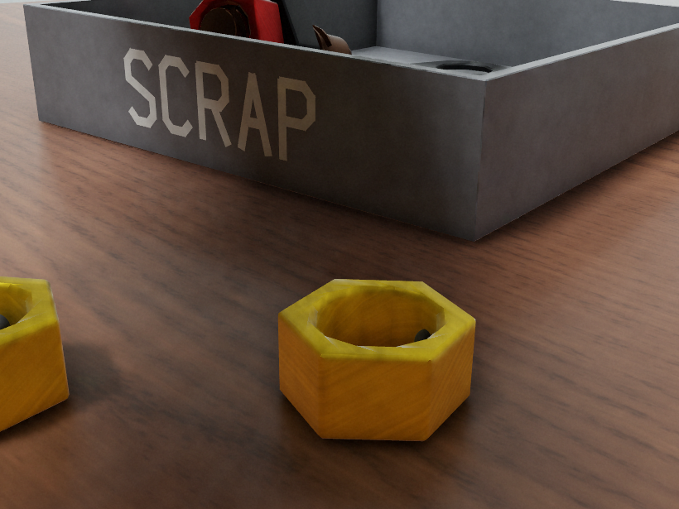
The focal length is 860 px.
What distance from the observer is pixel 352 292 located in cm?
15.6

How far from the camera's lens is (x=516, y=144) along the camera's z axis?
0.23 m

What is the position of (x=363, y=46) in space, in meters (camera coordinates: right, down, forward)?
(0.013, -0.112, 0.466)

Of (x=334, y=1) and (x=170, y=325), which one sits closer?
(x=170, y=325)

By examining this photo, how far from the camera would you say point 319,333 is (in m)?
0.14

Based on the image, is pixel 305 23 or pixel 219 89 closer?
pixel 219 89

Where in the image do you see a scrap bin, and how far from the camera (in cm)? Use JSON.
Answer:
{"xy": [243, 98], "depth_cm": 25.9}

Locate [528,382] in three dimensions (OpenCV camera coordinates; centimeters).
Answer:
(3.5, 2.4, 15.7)

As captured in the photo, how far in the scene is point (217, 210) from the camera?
24.3 centimetres

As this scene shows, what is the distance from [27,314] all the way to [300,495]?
0.06 m

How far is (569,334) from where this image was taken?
0.17m

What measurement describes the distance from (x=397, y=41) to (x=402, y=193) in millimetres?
254

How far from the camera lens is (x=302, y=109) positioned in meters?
0.25

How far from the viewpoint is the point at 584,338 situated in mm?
174

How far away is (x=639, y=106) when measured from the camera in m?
0.29

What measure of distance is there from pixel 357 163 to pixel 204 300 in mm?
70

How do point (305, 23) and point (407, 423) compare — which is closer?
point (407, 423)

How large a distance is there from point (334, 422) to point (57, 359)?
48 mm
